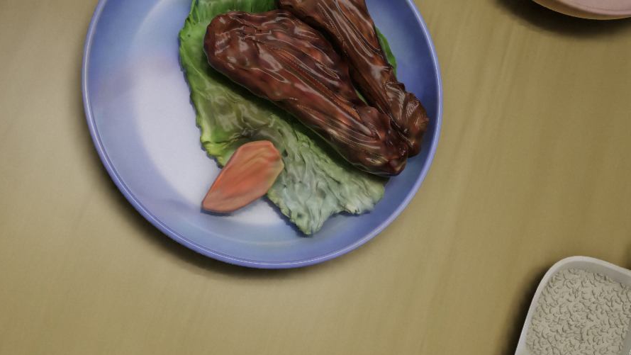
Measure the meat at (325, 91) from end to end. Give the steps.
Physical size ≈ 13.3 cm
Edge pixels: (216, 15), (407, 148)
Size in pixels = √((407 - 216)² + (148 - 15)²) = 233 px
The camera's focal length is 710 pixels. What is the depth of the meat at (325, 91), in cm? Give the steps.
Depth = focal length · physical size / size in pixels = 710 · 13.3 / 233 = 40.5 cm
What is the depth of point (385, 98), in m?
0.427
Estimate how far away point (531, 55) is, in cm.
48.6
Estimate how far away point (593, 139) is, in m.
0.491
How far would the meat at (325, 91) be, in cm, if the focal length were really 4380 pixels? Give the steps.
Depth = focal length · physical size / size in pixels = 4380 · 13.3 / 233 = 250.0 cm
